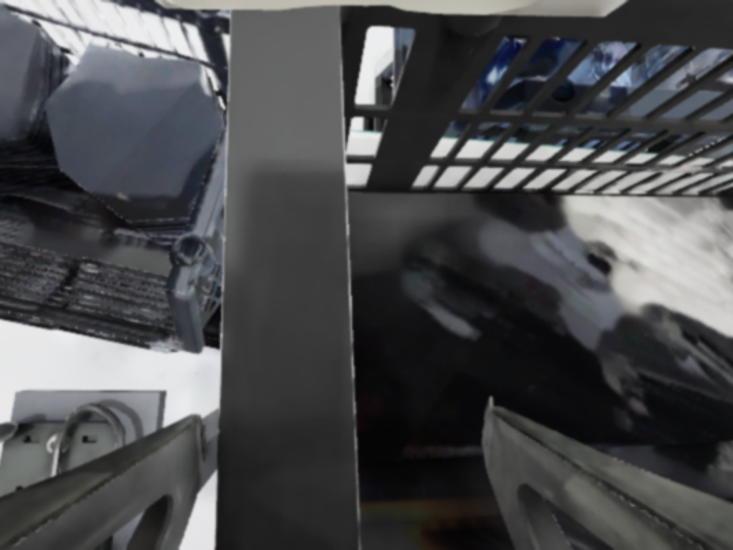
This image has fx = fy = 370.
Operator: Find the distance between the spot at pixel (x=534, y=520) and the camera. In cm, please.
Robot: 7.8 cm
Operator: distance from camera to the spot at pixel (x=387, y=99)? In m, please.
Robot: 0.910 m
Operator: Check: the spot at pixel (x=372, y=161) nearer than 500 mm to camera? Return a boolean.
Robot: true
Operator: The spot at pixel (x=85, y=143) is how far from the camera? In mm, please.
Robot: 376 mm
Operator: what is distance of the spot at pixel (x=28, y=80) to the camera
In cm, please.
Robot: 37.2 cm
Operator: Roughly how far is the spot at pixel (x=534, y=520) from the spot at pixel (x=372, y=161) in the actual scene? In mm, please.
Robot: 212 mm
